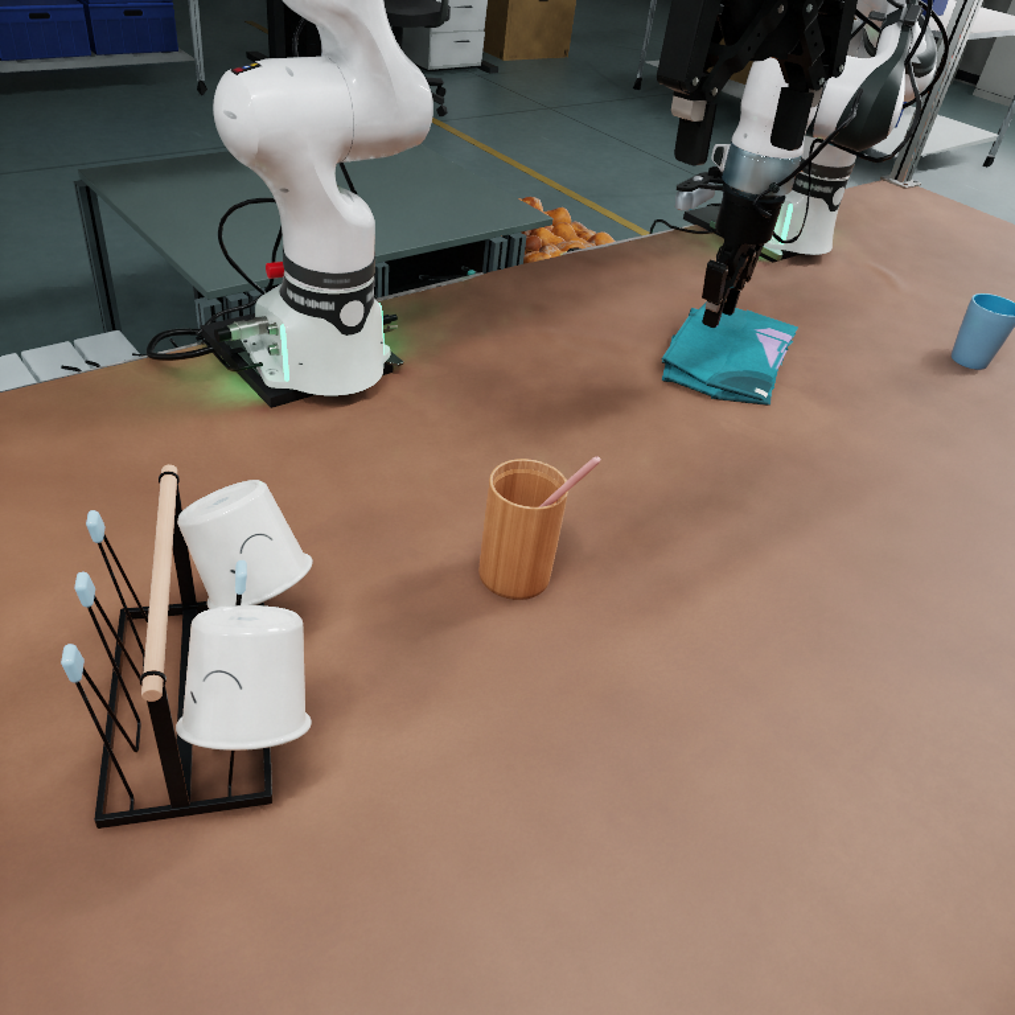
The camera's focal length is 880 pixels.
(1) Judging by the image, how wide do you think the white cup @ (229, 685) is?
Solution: 8.4 centimeters
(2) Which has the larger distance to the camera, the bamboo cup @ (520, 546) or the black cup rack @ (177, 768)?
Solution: the bamboo cup
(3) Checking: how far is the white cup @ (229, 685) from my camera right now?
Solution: 63.6 centimeters
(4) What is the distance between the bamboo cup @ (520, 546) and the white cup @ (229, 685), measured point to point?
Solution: 33.8 centimeters
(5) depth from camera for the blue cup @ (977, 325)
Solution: 142.2 centimeters
